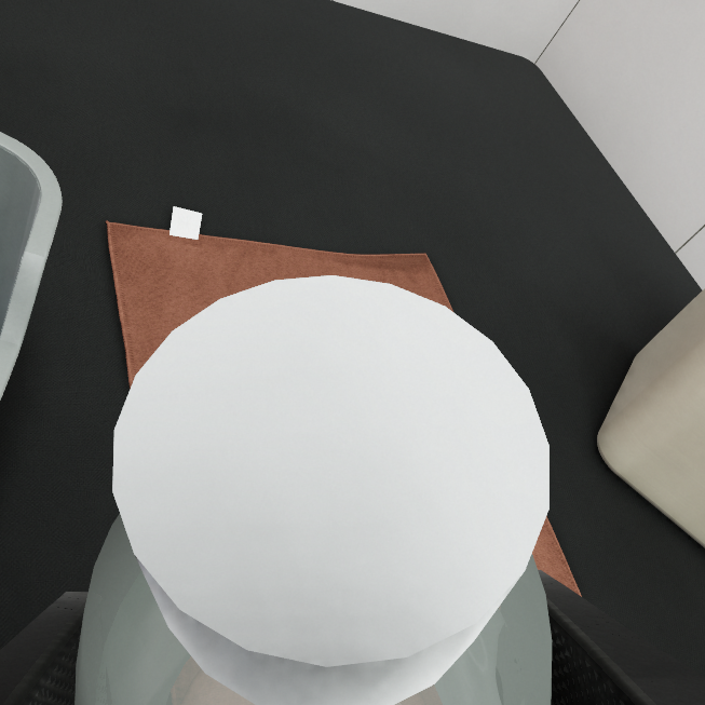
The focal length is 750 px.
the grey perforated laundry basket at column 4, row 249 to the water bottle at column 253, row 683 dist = 38.6 cm
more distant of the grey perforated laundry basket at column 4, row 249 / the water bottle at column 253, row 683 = the grey perforated laundry basket
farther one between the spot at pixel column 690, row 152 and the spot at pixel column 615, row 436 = the spot at pixel column 690, row 152
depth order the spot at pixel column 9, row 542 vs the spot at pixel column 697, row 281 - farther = the spot at pixel column 697, row 281
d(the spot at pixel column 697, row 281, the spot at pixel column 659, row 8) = 41.7 cm
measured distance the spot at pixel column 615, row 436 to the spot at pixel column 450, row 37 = 79.1 cm
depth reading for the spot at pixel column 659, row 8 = 116.7 cm
